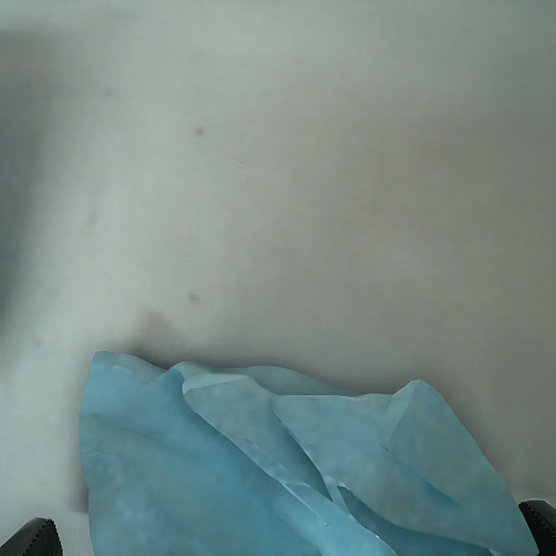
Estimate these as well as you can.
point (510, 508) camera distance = 3.1 inches
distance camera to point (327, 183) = 3.8 inches
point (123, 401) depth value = 3.6 inches
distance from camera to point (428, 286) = 3.9 inches
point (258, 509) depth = 3.9 inches
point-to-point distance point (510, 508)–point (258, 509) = 1.9 inches
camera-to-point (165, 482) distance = 3.5 inches
